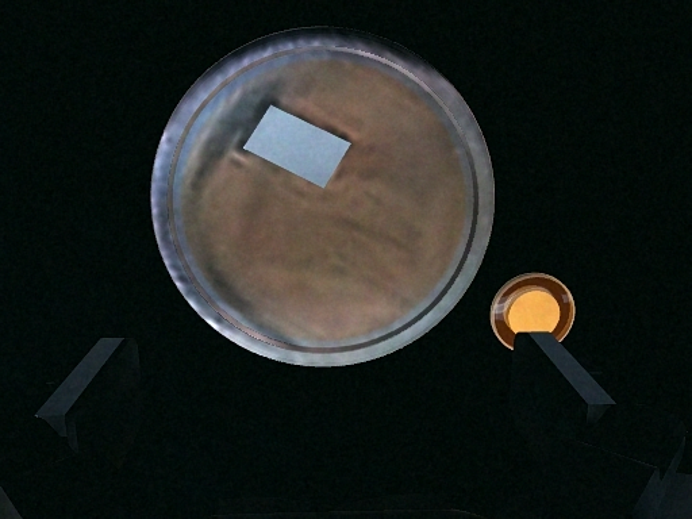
For the jaws to reach pixel (x=484, y=19), they need to travel 51 mm right, 84 mm up and 73 mm forward.
For the jaws to reach pixel (x=325, y=418), they need to travel 1 mm left, 56 mm down and 73 mm forward.
Relative to the jaws, the side-to-side position of pixel (x=141, y=352) is 66 mm left.
Pixel (x=141, y=352) lies ahead of the gripper tips, along the gripper axis, by 73 mm.
